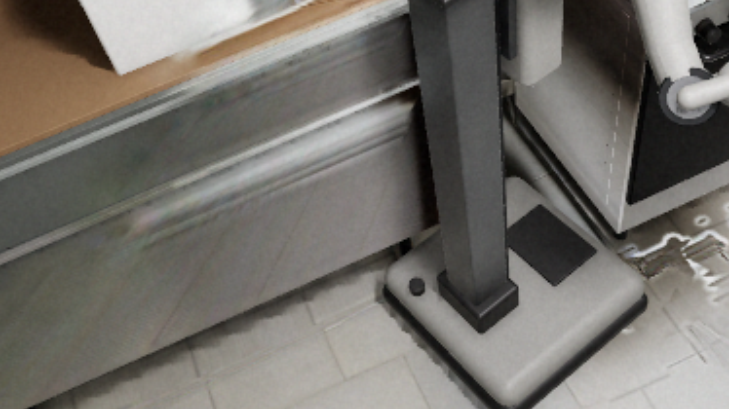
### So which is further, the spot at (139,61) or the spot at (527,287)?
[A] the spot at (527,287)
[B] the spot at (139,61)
A

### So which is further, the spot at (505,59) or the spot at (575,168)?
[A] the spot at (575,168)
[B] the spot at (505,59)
A

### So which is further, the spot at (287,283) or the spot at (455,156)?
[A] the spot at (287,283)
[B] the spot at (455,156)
A

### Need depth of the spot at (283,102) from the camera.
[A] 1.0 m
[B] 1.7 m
B

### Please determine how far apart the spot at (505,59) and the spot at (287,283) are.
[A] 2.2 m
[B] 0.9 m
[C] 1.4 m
B

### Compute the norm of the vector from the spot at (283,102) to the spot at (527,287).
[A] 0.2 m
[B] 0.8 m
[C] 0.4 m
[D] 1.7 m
B

